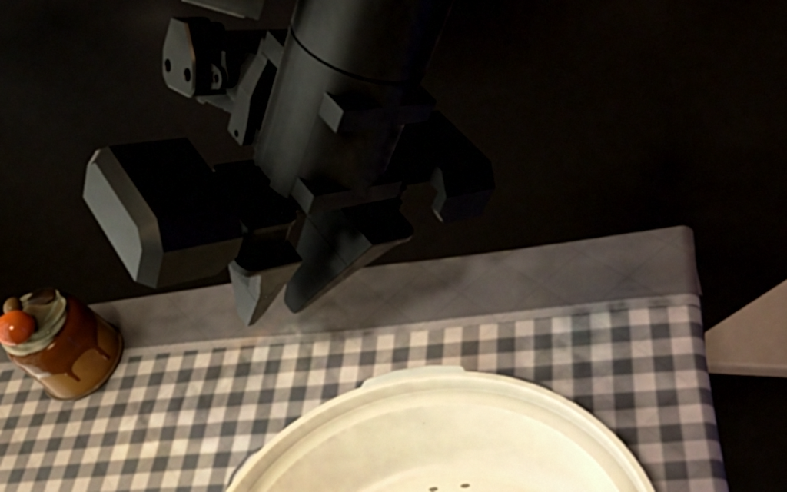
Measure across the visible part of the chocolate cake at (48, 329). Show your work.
Real size ≈ 7.9 cm
Opposite edges: (14, 297), (106, 383)
Size in pixels = √((106 - 14)² + (383 - 297)²) = 126 px
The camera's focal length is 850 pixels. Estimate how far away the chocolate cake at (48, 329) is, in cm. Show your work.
Distance = focal length × real size / size in pixels = 850 × 7.9 / 126 = 53.3 cm
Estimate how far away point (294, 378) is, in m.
0.51
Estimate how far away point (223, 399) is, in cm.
51.9
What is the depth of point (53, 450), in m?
0.54
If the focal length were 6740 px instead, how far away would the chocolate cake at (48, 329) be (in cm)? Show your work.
Distance = focal length × real size / size in pixels = 6740 × 7.9 / 126 = 422.6 cm
